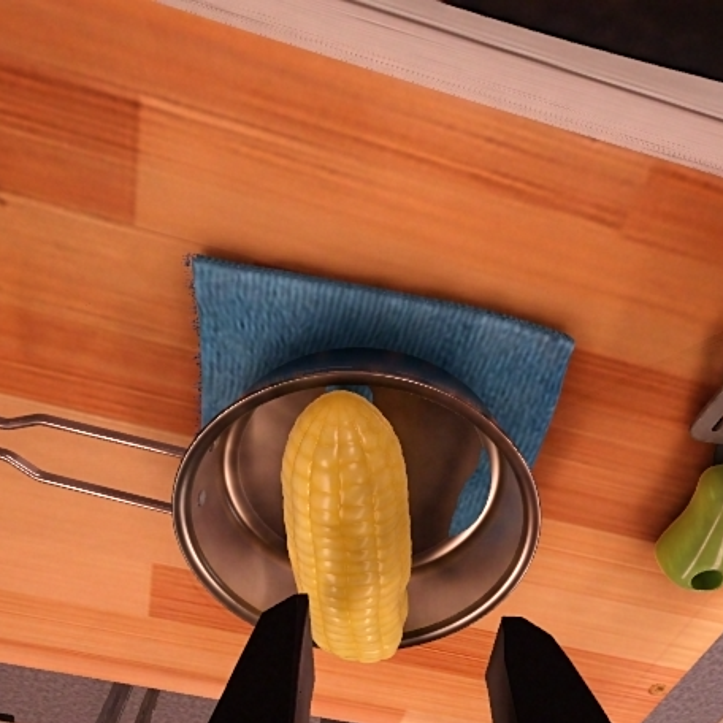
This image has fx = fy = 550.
what sideways move puts the gripper in line with the metal pan near (465, 577)?
[1] 2.2 centimeters to the left
[2] 2.2 centimeters to the right
2
How much does the wrist need to advance for the fingertips to be even with the metal pan near (465, 577)?
[1] 8.3 centimeters
[2] 4.1 centimeters
[3] 16.7 centimeters
[4] 33.6 centimeters
2
For alignment with the yellow corn cob near (340, 447), what lateral step should the arm take (cm)?
1.4 centimeters to the left
Along the approach axis only, how far from the fingertips to the yellow corn cob near (340, 447) (cm)?
1.6 centimeters
Is the gap between the fingertips and the spot at pixel (99, 37) smaller than 11 centimeters?
[1] Yes
[2] No
2
find the forward offset of the spot at pixel (457, 673) from the fingertips along the gripper's axis
[1] 2.3 centimeters
[2] 10.2 centimeters
[3] 3.7 centimeters
[4] 6.2 centimeters
4
Report the horizontal and vertical correction that brings the gripper in line with the spot at pixel (457, 673).
[1] 2.9 centimeters to the right / 10.5 centimeters down
[2] 2.9 centimeters to the right / 10.5 centimeters up
[3] 2.9 centimeters to the left / 10.5 centimeters down
[4] 2.9 centimeters to the left / 10.5 centimeters up
1
